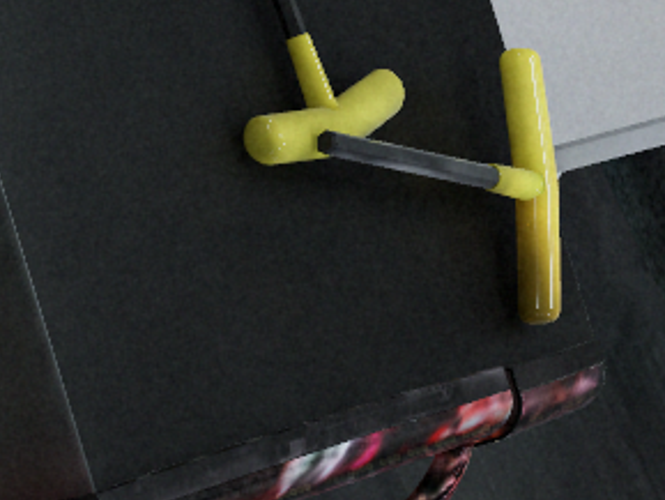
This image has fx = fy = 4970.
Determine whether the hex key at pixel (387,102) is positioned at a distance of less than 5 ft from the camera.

No.

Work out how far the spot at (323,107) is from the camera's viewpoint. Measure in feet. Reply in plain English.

It's 7.1 ft away.

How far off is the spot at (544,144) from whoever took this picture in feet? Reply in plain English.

The depth is 7.6 ft.

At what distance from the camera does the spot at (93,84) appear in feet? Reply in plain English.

About 6.7 ft from the camera.

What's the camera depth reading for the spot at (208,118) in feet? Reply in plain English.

The depth is 6.9 ft.

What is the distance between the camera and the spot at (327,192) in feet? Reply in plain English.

Close to 7.2 ft.

